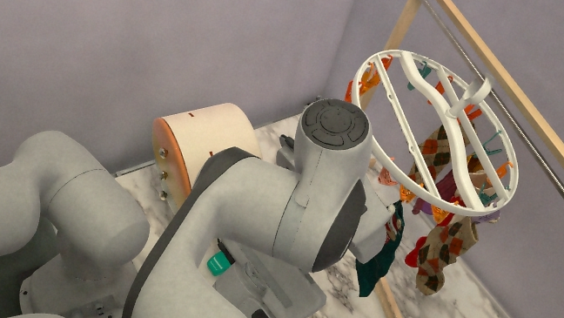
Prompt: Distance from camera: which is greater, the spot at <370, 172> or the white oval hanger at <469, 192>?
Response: spot at <370, 172>

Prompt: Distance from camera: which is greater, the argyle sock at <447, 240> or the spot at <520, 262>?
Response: spot at <520, 262>

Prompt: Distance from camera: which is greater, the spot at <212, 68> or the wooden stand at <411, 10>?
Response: spot at <212, 68>

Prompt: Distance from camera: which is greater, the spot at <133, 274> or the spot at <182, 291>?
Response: spot at <133, 274>

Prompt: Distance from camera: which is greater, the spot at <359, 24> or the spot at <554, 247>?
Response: spot at <359, 24>

